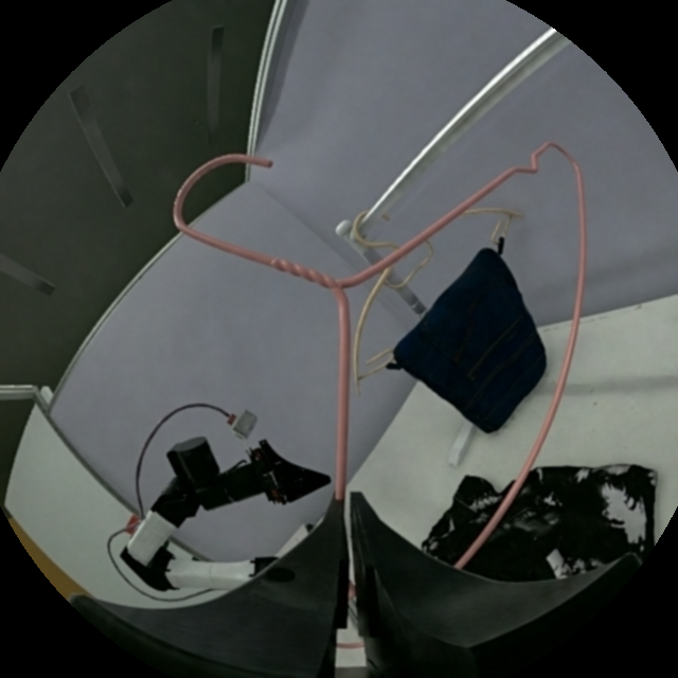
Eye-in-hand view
1. Report the depth value at the beige hanger at (x=355, y=355). Use m.
The beige hanger at (x=355, y=355) sits about 0.414 meters away.
2. Tell me the distance from the viewpoint to point (x=356, y=479). Use m.
Close to 0.680 meters.
3. The dark blue jeans at (x=494, y=328) nearer to the lens than the pink hanger at (x=188, y=231)? True or false?
False
4. I want to know how far point (x=363, y=481) is from the camera. Use m.
0.646 meters or so.
5. What's the camera depth reading for point (x=279, y=464) in m?
Its depth is about 0.351 meters.
6. which is deeper point (x=527, y=293) or the clothes rack at (x=431, y=150)
It's point (x=527, y=293).
7. what is distance of point (x=431, y=199) to the camera
Use m.
It's roughly 0.488 meters from the lens.
8. Measure the straight-line distance from the beige hanger at (x=355, y=355) to the pink hanger at (x=188, y=231). Use m.
Just about 0.335 meters.
